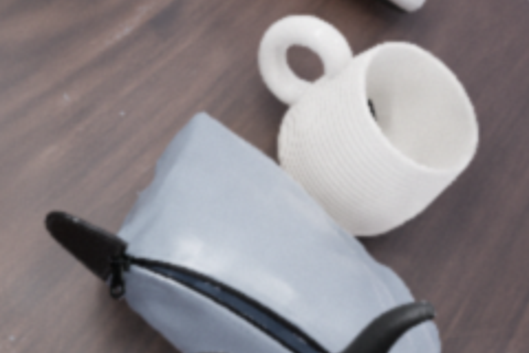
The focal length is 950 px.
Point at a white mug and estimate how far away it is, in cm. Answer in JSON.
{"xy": [413, 137], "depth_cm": 54.7}
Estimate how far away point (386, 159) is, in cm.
46.6
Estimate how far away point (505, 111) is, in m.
0.65
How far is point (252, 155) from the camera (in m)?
0.44
